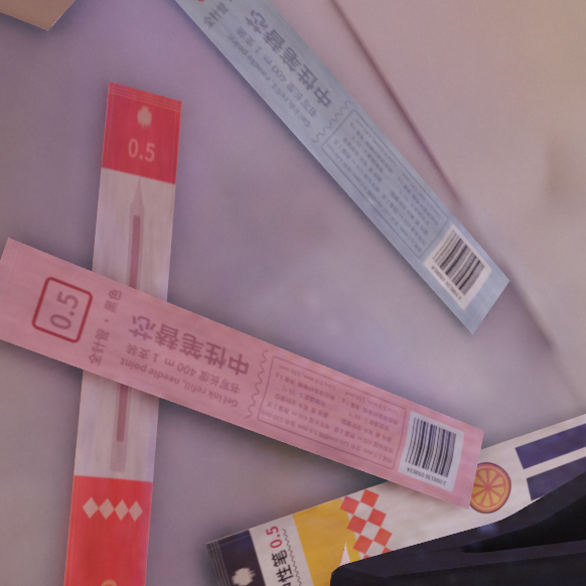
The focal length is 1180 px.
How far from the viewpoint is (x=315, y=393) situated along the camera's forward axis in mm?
369

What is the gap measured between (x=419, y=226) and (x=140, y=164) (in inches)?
4.02

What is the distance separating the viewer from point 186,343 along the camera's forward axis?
1.150 ft

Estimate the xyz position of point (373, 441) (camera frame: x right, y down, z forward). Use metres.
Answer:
(0.026, 0.048, 0.375)

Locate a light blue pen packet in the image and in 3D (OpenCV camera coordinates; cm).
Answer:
(356, 150), at (2.2, -4.8, 40.0)

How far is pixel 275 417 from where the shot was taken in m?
0.36

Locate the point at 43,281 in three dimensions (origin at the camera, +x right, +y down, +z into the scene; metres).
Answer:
(-0.070, -0.003, 0.335)

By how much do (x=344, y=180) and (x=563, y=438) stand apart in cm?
12.4

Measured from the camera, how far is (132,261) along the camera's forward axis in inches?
13.83

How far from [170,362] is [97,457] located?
0.04 m

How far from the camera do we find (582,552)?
127 millimetres

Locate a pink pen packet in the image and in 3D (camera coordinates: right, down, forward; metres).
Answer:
(432, 449), at (0.046, 0.052, 0.385)

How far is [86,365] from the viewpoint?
0.34 meters

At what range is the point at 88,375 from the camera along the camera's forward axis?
1.113 ft

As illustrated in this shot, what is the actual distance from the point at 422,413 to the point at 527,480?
2.04 inches

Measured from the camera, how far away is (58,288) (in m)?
0.34
